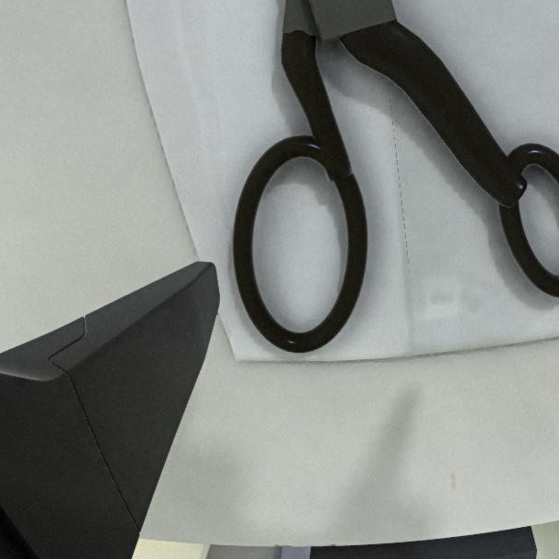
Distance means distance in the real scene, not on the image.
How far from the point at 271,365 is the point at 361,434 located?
0.054 meters

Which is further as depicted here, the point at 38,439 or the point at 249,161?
the point at 249,161

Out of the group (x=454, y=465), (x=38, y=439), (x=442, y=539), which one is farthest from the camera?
(x=442, y=539)

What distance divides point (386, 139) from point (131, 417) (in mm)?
128

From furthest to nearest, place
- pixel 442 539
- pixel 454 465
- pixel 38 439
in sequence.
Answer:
pixel 442 539
pixel 454 465
pixel 38 439

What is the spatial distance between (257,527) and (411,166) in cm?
21.8

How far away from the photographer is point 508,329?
0.629ft

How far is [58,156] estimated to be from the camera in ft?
0.665

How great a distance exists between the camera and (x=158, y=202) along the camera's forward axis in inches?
7.97

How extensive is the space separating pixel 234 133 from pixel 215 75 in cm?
2.2

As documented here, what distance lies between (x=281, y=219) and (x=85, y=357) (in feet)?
0.419

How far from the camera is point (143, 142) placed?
0.633 ft

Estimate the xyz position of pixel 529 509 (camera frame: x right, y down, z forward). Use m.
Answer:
(0.128, 0.128, 0.242)

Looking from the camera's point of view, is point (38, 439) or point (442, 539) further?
point (442, 539)

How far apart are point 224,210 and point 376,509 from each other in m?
0.173

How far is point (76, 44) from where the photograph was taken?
0.594 feet

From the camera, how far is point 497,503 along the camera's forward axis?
0.242 metres

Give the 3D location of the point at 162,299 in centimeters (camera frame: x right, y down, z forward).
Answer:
(-2.1, 0.4, 9.1)

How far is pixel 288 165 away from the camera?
0.181 meters

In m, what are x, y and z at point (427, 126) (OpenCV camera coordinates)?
(0.049, -0.051, 0.166)

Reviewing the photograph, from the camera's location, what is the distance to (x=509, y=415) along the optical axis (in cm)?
21.6

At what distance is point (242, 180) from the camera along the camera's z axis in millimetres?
188
